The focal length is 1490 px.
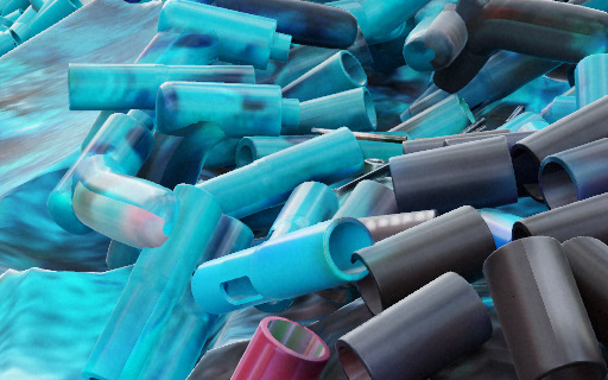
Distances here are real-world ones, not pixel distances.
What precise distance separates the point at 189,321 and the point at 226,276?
0.082 m

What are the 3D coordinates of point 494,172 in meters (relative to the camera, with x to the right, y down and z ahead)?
(0.093, -0.008, 0.725)

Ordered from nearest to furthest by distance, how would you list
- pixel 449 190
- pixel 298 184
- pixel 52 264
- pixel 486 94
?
pixel 449 190 < pixel 298 184 < pixel 52 264 < pixel 486 94

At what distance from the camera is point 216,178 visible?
33.77 inches

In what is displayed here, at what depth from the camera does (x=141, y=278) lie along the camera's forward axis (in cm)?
78.3

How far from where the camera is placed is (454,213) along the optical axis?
0.680m

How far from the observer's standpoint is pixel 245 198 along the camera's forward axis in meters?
0.853

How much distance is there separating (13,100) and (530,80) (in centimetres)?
42.9

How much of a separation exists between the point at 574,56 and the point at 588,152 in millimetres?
243

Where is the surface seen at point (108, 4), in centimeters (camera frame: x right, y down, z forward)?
(-18.1, -17.2, 137.8)

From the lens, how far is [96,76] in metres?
0.924

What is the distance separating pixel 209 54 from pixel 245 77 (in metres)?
0.038

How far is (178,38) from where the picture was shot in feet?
3.151

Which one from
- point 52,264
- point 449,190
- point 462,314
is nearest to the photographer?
point 462,314

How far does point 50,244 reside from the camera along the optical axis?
0.961m

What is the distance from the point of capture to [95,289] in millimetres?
849

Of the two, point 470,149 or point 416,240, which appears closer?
point 416,240

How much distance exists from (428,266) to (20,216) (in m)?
0.383

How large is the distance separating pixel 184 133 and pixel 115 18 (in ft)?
1.469

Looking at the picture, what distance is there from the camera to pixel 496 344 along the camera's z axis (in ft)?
2.132

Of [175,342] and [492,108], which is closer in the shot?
[175,342]

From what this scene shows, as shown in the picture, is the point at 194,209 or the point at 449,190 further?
the point at 194,209

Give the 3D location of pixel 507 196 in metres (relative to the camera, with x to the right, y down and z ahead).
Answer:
(0.100, 0.003, 0.730)
